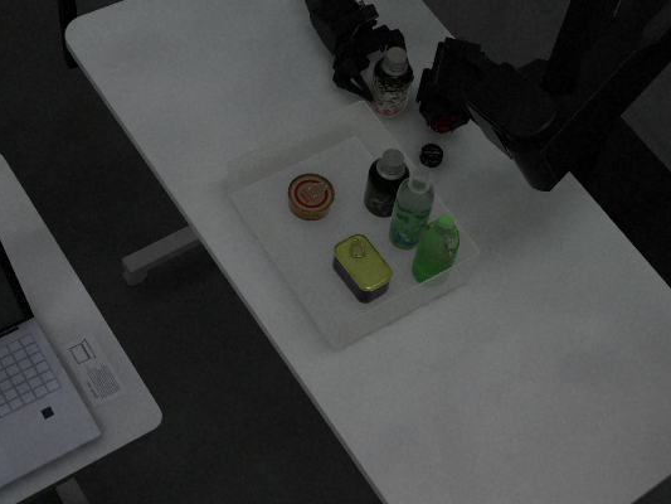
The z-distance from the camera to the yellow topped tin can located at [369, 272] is 2.1 m.
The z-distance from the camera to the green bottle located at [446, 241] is 2.0 m.
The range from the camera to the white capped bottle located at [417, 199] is 2.0 m.
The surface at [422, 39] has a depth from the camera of 2.4 m.
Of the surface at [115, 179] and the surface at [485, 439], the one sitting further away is the surface at [115, 179].
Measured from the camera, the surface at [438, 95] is 2.2 m away.
